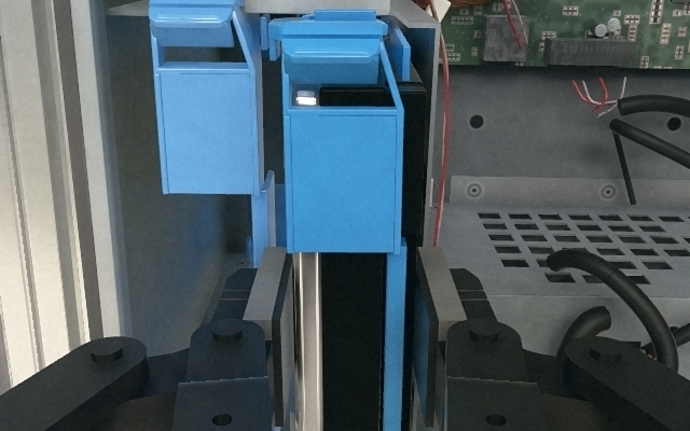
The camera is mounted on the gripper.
Input: Estimate the distance between the camera and point (108, 113). Give it in millimeters. Just the number.
Output: 150
Input: If I drew a straight line from the blue drive caddy at (368, 331) to the cable at (626, 291), how long would it be in millimeters? Just the number.
Output: 99
Input: Identify whichever of the cable at (626, 291) and the blue drive caddy at (368, 331) lies farther from the camera.
Output: cable
Input: So how far is point (229, 333) from point (108, 113) in millimeters? Just the number.
Output: 59
Input: What distance separates point (597, 426) from point (5, 207) in millimeters? Just the number.
Output: 300
Input: Less than 200 mm between the lens and point (369, 75)? True or false?
Output: True.
